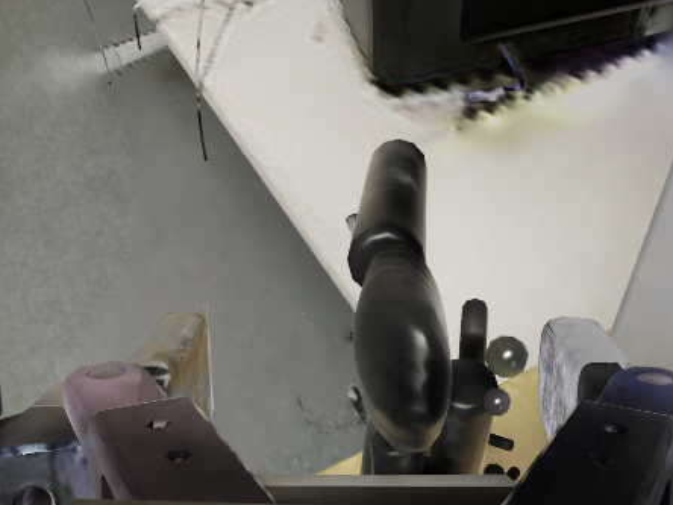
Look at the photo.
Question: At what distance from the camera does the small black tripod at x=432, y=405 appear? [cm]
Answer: 14.7 centimeters.

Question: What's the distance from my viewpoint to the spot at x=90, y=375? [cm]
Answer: 12.4 centimeters.

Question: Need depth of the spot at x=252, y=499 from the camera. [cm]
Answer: 8.0 centimeters.

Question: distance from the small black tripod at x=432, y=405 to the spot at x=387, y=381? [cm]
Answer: 0.9 centimeters.

